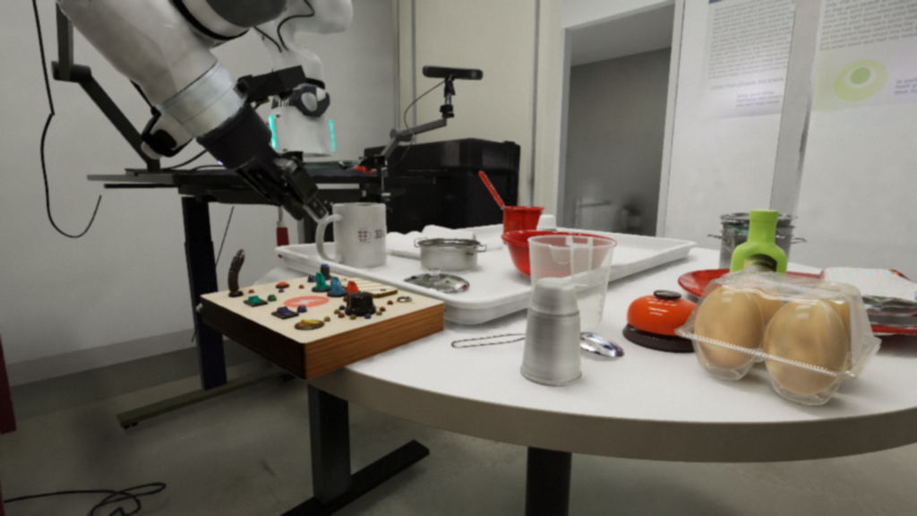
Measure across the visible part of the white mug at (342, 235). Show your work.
Physical span ≈ 10.7 cm
Opposite edges: (316, 235), (385, 235)
Span in the image = 385 − 316 = 69 px
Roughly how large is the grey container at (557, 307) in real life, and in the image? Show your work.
Physical span ≈ 7.6 cm
Opposite edges: (551, 277), (551, 386)
Span in the image = 386 − 277 = 109 px
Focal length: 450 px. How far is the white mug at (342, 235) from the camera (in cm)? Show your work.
Depth = focal length × physical span ÷ span in the image = 450 × 10.7 ÷ 69 = 69.8 cm
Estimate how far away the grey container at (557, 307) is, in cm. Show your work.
Depth = focal length × physical span ÷ span in the image = 450 × 7.6 ÷ 109 = 31.4 cm
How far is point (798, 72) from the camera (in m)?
1.423
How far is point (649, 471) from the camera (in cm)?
137.1
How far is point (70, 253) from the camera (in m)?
1.953
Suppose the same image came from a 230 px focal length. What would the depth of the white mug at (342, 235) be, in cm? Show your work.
Depth = focal length × physical span ÷ span in the image = 230 × 10.7 ÷ 69 = 35.7 cm
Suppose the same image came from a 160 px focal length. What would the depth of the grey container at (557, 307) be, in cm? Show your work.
Depth = focal length × physical span ÷ span in the image = 160 × 7.6 ÷ 109 = 11.2 cm
